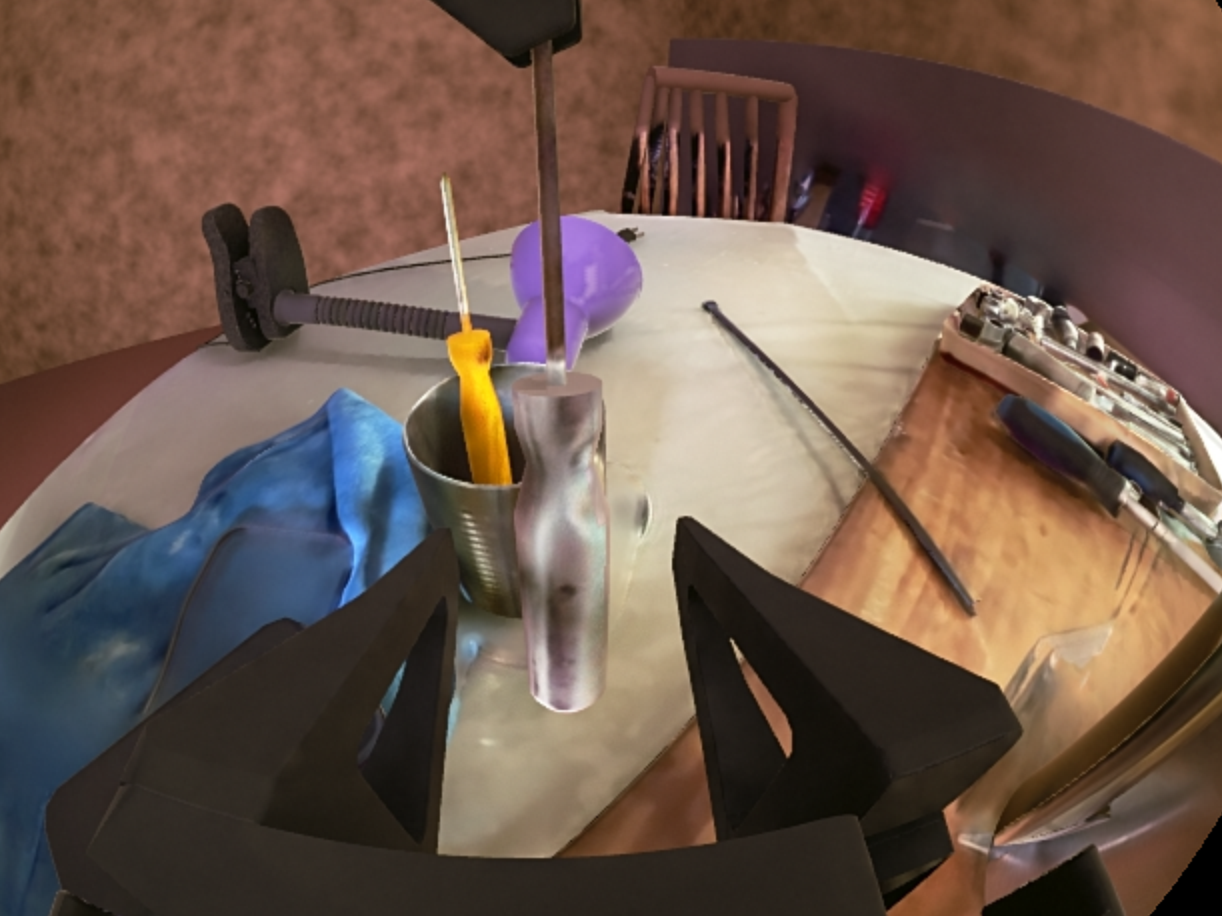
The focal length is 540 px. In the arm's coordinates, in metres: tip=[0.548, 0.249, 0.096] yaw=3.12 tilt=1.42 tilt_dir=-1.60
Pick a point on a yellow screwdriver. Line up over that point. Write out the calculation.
Yellow screwdriver: pixel (493, 461)
Where the gripper would land: (560, 658)
Error right in the image ≈ -0.026 m
Error up in the image ≈ 0.104 m
Image right, in the arm's axes = (cos(yaw), sin(yaw)) = (cos(3.12), sin(3.12)) = (-1.000, 0.022)
Image up, in the arm's axes = (-sin(yaw), cos(yaw)) = (-0.022, -1.000)
Move = error right × image right + error up × image up = -0.026 × (-1.000, 0.022) + 0.104 × (-0.022, -1.000) = (0.024, -0.105) m
Target = tip + move = (0.548, 0.249) + (0.024, -0.105) = (0.572, 0.144) m
Length of the move = √(0.024² + (-0.105)²) = 0.108 m
Lined up before moving (within 0.02 m)? 0.108 ≥ 0.02, so no
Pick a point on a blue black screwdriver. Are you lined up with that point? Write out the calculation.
Blue black screwdriver: pixel (1107, 489)
Where the gripper would land: (560, 658)
Error right in the image ≈ 0.367 m
Error up in the image ≈ 0.065 m
Image right, in the arm's axes = (cos(yaw), sin(yaw)) = (cos(3.12), sin(3.12)) = (-1.000, 0.022)
Image up, in the arm's axes = (-sin(yaw), cos(yaw)) = (-0.022, -1.000)
Move = error right × image right + error up × image up = 0.367 × (-1.000, 0.022) + 0.065 × (-0.022, -1.000) = (-0.368, -0.057) m
Target = tip + move = (0.548, 0.249) + (-0.368, -0.057) = (0.180, 0.192) m
Length of the move = √((-0.368)² + (-0.057)²) = 0.372 m
Lined up (within 0.02 m)? 0.372 ≥ 0.02, so no
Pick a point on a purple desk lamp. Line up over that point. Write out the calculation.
Purple desk lamp: pixel (275, 301)
Where the gripper would land: (560, 658)
Error right in the image ≈ -0.216 m
Error up in the image ≈ 0.297 m
Image right, in the arm's axes = (cos(yaw), sin(yaw)) = (cos(3.12), sin(3.12)) = (-1.000, 0.022)
Image up, in the arm's axes = (-sin(yaw), cos(yaw)) = (-0.022, -1.000)
Move = error right × image right + error up × image up = -0.216 × (-1.000, 0.022) + 0.297 × (-0.022, -1.000) = (0.209, -0.302) m
Target = tip + move = (0.548, 0.249) + (0.209, -0.302) = (0.757, -0.053) m
Length of the move = √(0.209² + (-0.302)²) = 0.367 m
Lined up before moving (within 0.02 m)? 0.367 ≥ 0.02, so no
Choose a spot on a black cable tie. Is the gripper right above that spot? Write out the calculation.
Black cable tie: pixel (965, 593)
Where the gripper would land: (560, 658)
Error right in the image ≈ 0.187 m
Error up in the image ≈ 0.024 m
Image right, in the arm's axes = (cos(yaw), sin(yaw)) = (cos(3.12), sin(3.12)) = (-1.000, 0.022)
Image up, in the arm's axes = (-sin(yaw), cos(yaw)) = (-0.022, -1.000)
Move = error right × image right + error up × image up = 0.187 × (-1.000, 0.022) + 0.024 × (-0.022, -1.000) = (-0.188, -0.020) m
Target = tip + move = (0.548, 0.249) + (-0.188, -0.020) = (0.360, 0.229) m
Length of the move = √((-0.188)² + (-0.020)²) = 0.189 m
Lined up (within 0.02 m)? 0.189 ≥ 0.02, so no
